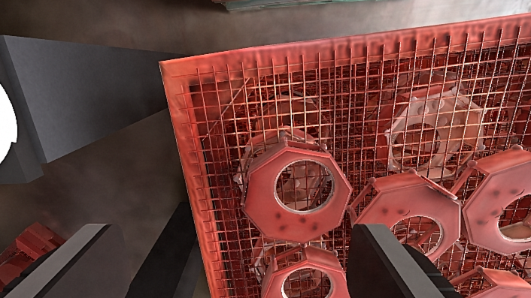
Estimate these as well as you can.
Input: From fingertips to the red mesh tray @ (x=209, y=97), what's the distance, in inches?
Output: 11.1 inches
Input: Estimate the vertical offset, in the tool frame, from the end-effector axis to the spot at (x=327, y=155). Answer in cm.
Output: down: 3.9 centimeters
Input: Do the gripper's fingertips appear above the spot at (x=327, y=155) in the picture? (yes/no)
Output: no
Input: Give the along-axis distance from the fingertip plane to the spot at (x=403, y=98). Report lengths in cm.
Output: 28.7 centimeters
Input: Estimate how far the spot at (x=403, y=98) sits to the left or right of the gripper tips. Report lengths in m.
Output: right: 0.181 meters
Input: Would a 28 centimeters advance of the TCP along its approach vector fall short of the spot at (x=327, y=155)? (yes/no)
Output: no
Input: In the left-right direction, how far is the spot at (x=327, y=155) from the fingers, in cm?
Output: right: 7.7 centimeters
